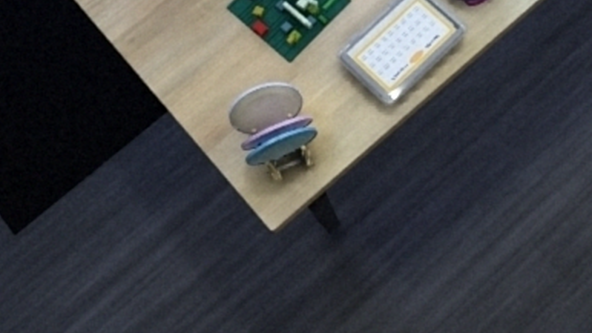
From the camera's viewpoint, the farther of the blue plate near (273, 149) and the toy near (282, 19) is the toy.
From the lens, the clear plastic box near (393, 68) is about 3 feet away.
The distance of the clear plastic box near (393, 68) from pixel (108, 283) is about 4 feet.
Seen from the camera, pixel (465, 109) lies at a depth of 6 feet.
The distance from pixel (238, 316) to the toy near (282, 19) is 4 feet.
